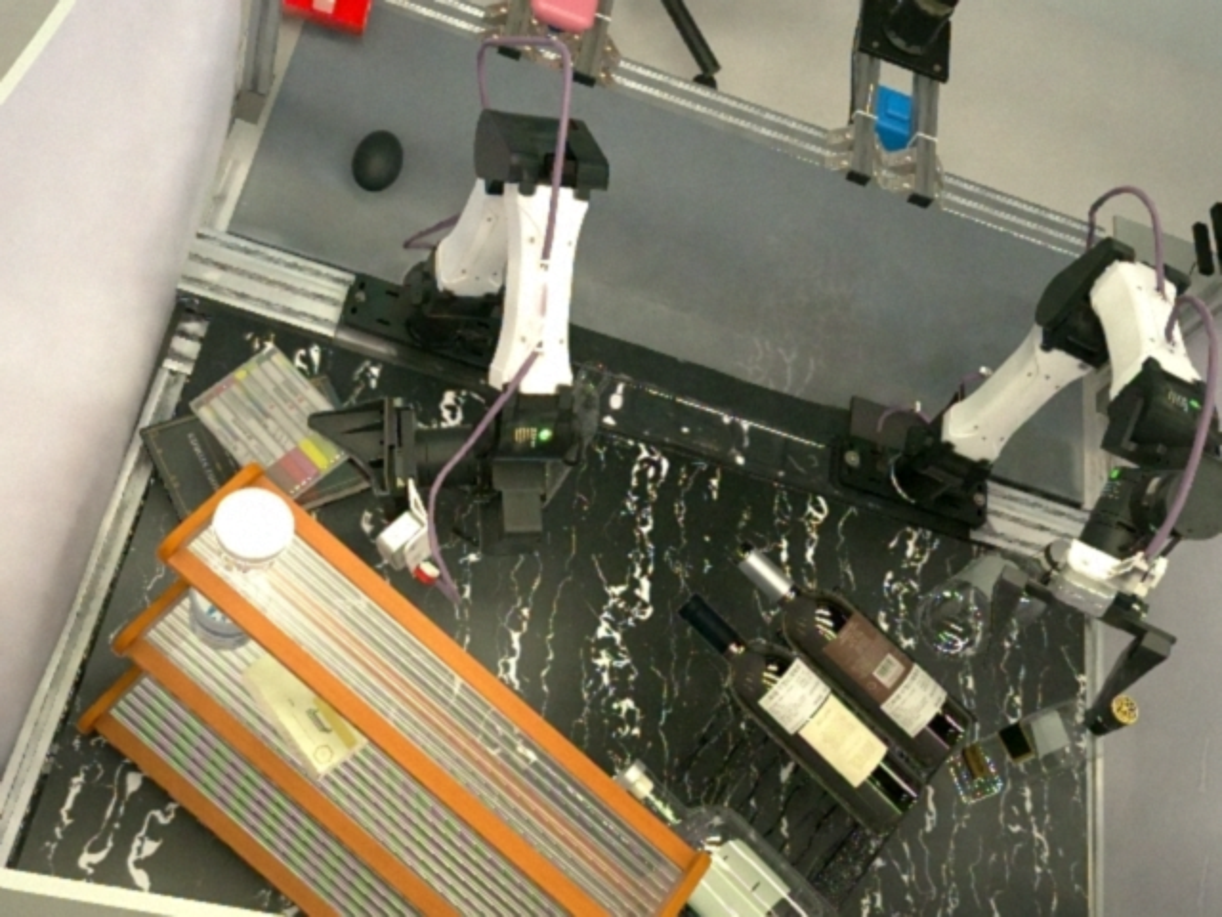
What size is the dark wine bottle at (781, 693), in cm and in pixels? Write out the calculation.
True size ≈ 29.2 cm
Edge pixels: (685, 601), (907, 815)
Size in the image = √((907 - 685)² + (815 - 601)²) = 308 px
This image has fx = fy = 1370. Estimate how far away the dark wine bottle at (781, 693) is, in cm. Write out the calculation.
Distance from the camera = focal length × true size / size in the image = 1370 × 29.2 / 308 = 129.9 cm
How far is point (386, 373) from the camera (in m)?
1.538
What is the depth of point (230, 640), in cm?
117.0
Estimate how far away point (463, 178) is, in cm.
169.1
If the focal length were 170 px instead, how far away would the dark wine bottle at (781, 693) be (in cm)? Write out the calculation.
Distance from the camera = focal length × true size / size in the image = 170 × 29.2 / 308 = 16.1 cm
